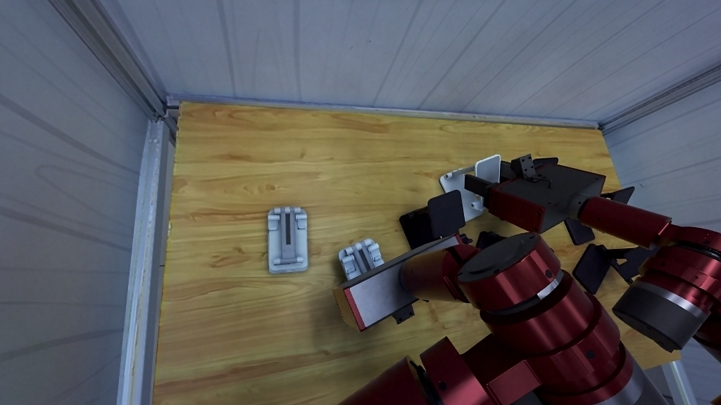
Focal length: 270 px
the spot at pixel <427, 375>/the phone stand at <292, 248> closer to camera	spot at pixel <427, 375>
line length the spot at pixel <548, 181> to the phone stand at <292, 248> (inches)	16.1
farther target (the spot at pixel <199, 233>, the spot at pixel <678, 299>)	spot at pixel <199, 233>
